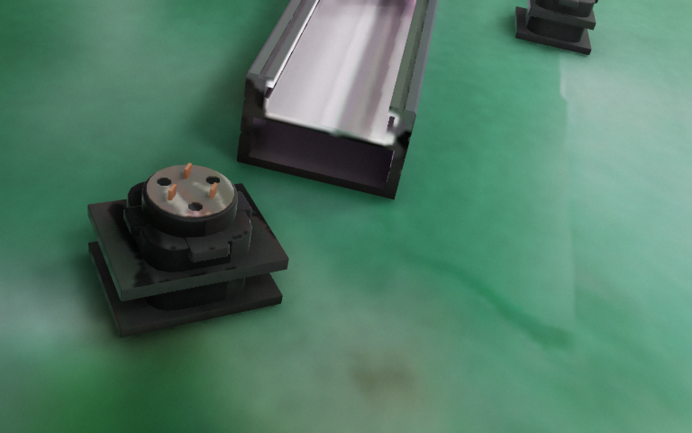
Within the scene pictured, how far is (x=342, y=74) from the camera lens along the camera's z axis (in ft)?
1.125

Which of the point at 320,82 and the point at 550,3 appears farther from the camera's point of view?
the point at 550,3

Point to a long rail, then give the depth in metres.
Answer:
(319, 62), 0.348 metres

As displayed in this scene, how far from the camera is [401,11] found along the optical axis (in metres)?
0.408

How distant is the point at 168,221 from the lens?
0.769 feet

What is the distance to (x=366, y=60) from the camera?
35.7cm

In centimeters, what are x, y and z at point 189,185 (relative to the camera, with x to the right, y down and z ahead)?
(-4.7, -0.9, 24.5)

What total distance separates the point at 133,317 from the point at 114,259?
0.061ft

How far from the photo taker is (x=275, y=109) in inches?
12.21

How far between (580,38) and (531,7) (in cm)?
3.7

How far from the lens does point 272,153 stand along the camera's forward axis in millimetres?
325

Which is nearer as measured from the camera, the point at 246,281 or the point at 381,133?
the point at 246,281

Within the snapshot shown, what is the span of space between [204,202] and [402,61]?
0.408ft

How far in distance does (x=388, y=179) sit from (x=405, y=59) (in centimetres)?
5.2

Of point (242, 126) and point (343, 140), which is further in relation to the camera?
point (343, 140)

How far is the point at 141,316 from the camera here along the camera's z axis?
0.798 ft

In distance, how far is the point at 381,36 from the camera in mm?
380

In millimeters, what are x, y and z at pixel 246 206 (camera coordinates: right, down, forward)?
(-31, -3, 254)
